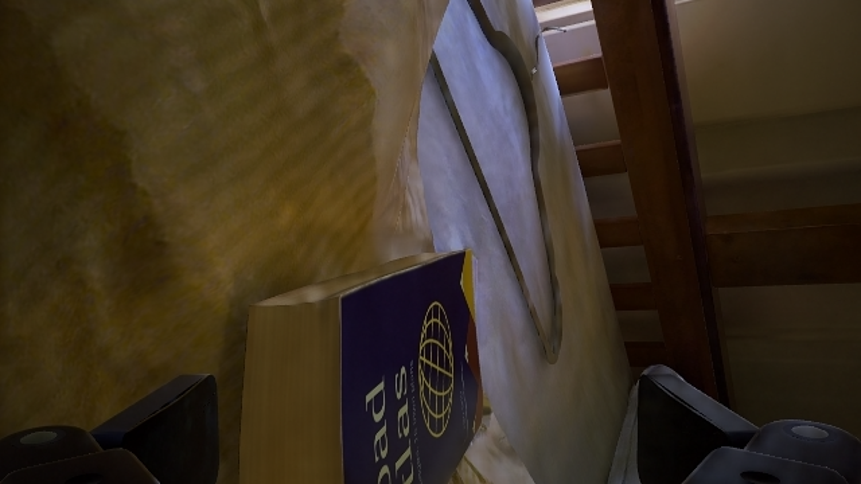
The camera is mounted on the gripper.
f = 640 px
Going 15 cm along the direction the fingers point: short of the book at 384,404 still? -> no
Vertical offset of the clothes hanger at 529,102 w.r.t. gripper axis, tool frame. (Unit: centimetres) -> up by 13.9 cm
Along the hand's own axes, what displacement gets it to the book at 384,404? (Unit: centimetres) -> left by 1.4 cm, down by 1.9 cm and forward by 6.9 cm
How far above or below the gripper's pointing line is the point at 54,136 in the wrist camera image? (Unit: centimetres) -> up by 6.0 cm
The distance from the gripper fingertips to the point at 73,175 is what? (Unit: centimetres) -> 10.6 cm
